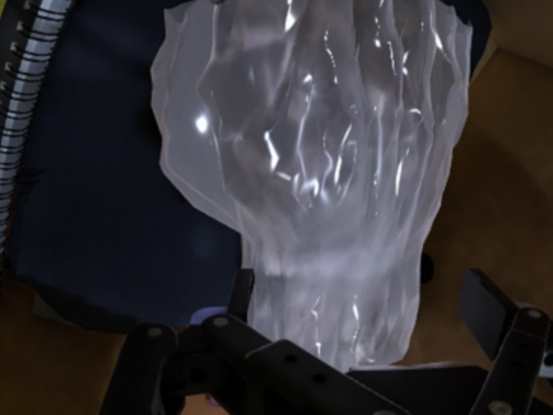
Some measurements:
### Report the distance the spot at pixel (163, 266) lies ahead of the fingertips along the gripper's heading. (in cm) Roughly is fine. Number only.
3

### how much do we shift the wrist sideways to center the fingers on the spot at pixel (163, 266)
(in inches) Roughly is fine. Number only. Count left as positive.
+4

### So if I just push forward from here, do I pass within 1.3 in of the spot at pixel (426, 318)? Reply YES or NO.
NO.

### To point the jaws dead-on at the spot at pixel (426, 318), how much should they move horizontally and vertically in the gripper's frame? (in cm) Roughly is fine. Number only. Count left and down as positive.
[-5, +4]

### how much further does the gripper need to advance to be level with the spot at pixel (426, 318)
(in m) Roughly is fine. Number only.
0.03

